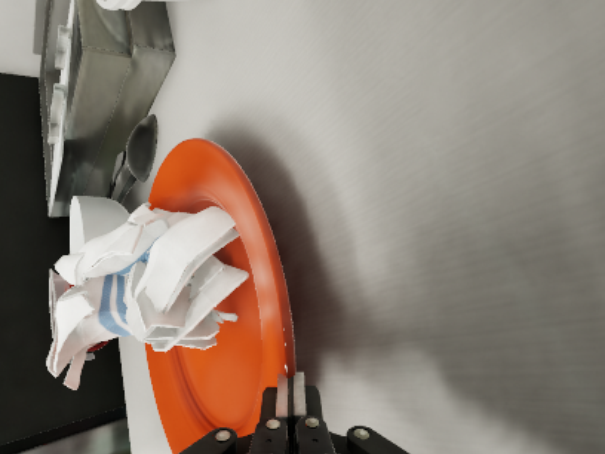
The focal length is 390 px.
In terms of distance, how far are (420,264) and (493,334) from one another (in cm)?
3.7

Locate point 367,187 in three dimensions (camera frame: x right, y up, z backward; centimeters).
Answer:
(3.1, 2.0, -19.2)

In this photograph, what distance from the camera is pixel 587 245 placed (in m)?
0.124

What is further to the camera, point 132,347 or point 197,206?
point 132,347

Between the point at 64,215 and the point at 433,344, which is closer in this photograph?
the point at 433,344

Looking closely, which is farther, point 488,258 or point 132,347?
point 132,347

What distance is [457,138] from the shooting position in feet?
0.501

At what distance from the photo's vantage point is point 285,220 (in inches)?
9.83

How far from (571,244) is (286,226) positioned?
15.4cm

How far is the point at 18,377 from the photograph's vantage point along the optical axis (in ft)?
2.035

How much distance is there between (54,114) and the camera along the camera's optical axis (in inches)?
19.37

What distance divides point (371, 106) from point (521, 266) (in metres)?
0.094

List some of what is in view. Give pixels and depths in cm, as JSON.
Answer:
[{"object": "striped cloth", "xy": [156, 288], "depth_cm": 24.5}]

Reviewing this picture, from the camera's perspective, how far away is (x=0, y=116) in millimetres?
704

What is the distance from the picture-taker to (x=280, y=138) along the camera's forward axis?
0.807 feet

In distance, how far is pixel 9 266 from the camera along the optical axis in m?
0.651

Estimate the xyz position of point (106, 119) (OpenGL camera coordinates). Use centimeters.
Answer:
(-23.3, 12.9, -44.4)

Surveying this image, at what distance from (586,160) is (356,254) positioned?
0.106 m
